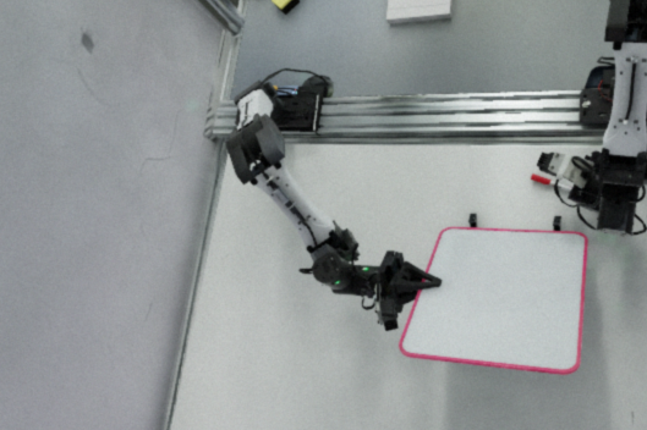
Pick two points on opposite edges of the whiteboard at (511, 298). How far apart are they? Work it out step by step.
Actual span ~ 28.2 cm
Edge pixels: (417, 292), (584, 304)
Span in pixels = sqrt((584 - 417)**2 + (304 - 292)**2) = 167 px
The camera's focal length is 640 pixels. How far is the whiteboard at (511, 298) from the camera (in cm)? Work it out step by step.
Distance = focal length * actual span / span in pixels = 640 * 28.2 / 167 = 108.1 cm
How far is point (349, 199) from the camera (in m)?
1.450
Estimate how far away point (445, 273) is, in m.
1.174
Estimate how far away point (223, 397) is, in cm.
141.2
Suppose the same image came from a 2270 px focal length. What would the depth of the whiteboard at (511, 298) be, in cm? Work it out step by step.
Distance = focal length * actual span / span in pixels = 2270 * 28.2 / 167 = 383.3 cm
